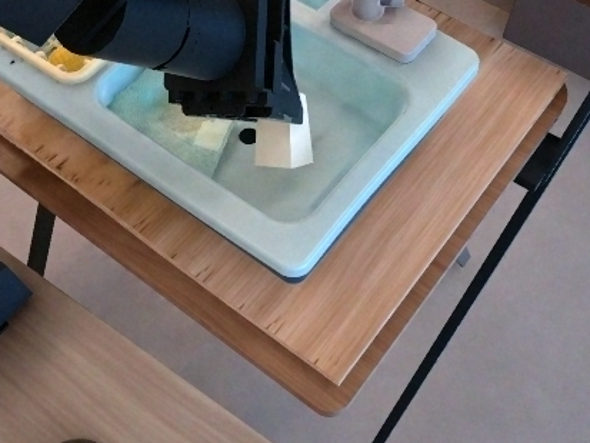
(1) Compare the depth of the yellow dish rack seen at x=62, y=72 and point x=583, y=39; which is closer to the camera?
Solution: the yellow dish rack seen at x=62, y=72
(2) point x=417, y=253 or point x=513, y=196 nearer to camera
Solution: point x=417, y=253
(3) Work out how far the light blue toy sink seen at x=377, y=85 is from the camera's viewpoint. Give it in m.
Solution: 0.534 meters
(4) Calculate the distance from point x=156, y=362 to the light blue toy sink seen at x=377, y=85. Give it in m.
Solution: 0.296 meters
